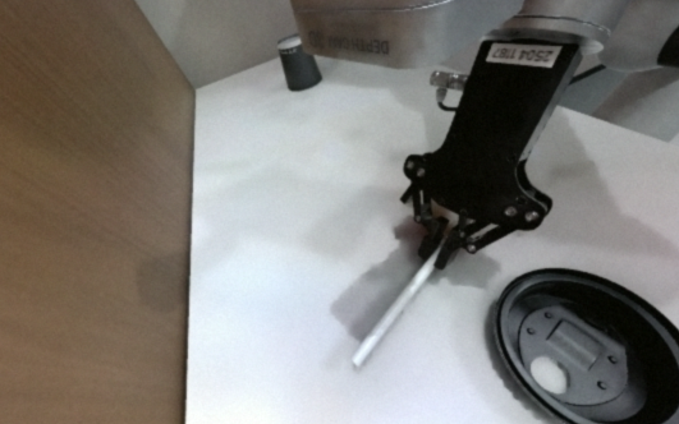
What distance separates the spot at pixel (544, 282) from the spot at pixel (379, 92) in millimeters? Tell me briefly. Best guess: 396 millimeters.
How far off is the spot at pixel (248, 102) from whoever took this picture in millimeters? Answer in a sentence. The spot at pixel (248, 102) sits about 558 millimeters away.
How far into the scene is the black cup lid located at (647, 364), counting from the camera in millimeters? Answer in a sentence. It's about 142 millimeters away.
Camera distance of the spot at pixel (513, 92) in millimeters? Answer in a sentence. The depth is 123 millimeters.
Where along the depth axis is the white straw located at (400, 303), counting from the camera in millimeters? Tell me briefly. 177 millimeters.
How far back from the lens is the spot at pixel (253, 236) in millimeters? Tell me briefly. Maybe 285 millimeters.
Estimate how far from the lens the spot at pixel (379, 92) is. (in millimeters) Tell me briefly. About 444 millimeters.
what is distance of the spot at pixel (218, 12) to the camera
(in millimeters) Answer in a sentence. I'd estimate 628 millimeters.
